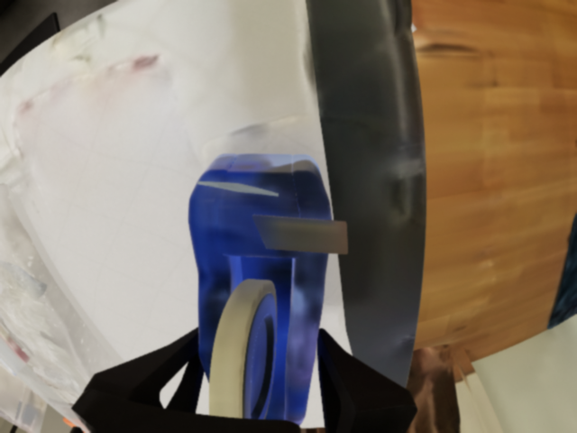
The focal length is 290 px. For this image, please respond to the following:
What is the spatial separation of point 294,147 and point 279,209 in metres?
0.055

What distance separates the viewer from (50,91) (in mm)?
132

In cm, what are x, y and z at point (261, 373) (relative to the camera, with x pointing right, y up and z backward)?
(-1.5, -8.7, -14.3)

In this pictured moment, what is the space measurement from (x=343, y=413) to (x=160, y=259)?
15.9 cm

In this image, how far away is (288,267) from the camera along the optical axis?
0.574 feet

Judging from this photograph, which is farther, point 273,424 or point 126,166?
point 126,166

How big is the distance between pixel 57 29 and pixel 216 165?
0.430 metres

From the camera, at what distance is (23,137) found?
0.471ft

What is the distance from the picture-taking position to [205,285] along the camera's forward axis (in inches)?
5.32

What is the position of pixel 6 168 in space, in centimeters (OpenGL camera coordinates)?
(-23.3, 4.0, -15.3)

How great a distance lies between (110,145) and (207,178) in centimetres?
8.8

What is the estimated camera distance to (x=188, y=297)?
0.672ft

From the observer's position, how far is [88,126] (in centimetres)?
14.5

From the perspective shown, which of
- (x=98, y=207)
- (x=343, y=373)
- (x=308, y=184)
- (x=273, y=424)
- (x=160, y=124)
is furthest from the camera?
(x=98, y=207)

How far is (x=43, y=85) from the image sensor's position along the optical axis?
0.129 metres

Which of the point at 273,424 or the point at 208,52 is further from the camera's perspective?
the point at 208,52

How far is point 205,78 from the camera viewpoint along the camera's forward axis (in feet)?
0.451
